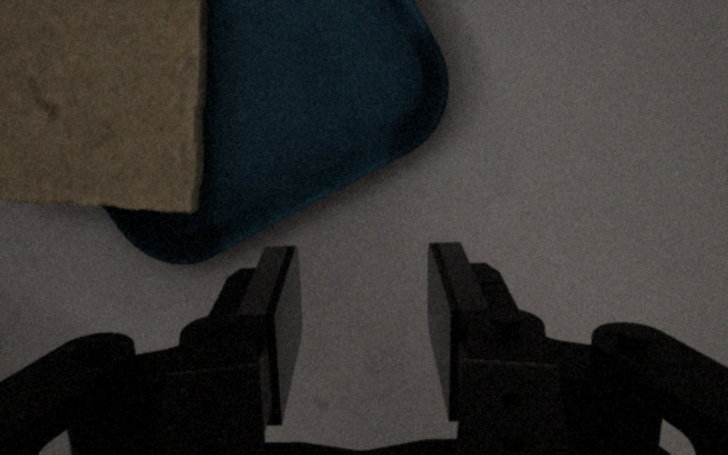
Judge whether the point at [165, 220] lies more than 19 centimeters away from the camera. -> Yes.
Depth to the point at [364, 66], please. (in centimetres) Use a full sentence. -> From where the picture was taken, the point at [364, 66] is about 31.1 centimeters away.
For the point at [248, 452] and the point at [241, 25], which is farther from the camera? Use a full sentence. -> In this photo, of the point at [248, 452] and the point at [241, 25], the more distant one is the point at [241, 25].
